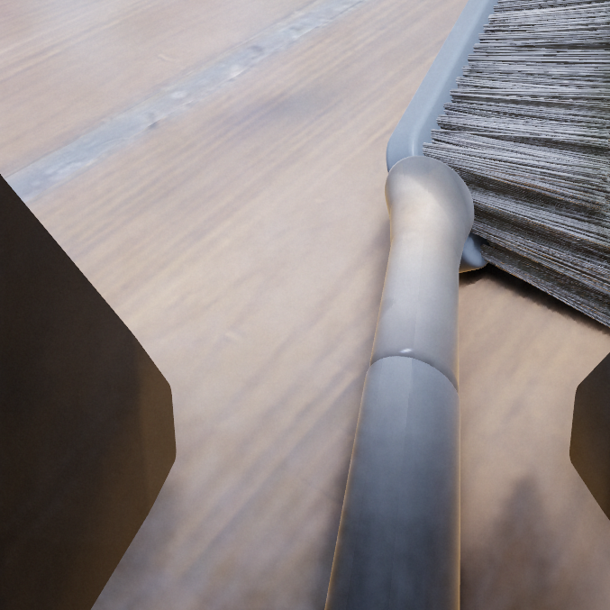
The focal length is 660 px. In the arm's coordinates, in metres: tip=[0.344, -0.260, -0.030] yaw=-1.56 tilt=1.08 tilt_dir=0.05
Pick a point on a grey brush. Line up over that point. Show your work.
Grey brush: pixel (571, 38)
Going straight down, the gripper lands at: (374, 441)
Error right in the picture ≈ 0.053 m
Error up in the picture ≈ 0.106 m
Picture right, in the arm's axes = (cos(yaw), sin(yaw)) = (cos(-1.56), sin(-1.56)) = (0.011, -1.000)
Picture up, in the arm's axes = (-sin(yaw), cos(yaw)) = (1.000, 0.011)
Move = error right × picture right + error up × picture up = 0.053 × (0.011, -1.000) + 0.106 × (1.000, 0.011) = (0.107, -0.052) m
Goal = tip + move = (0.344, -0.260) + (0.107, -0.052) = (0.451, -0.312) m
Distance to move = √(0.107² + (-0.052)²) = 0.119 m
Already lined up (within 0.02 m)? 0.119 ≥ 0.02, so no
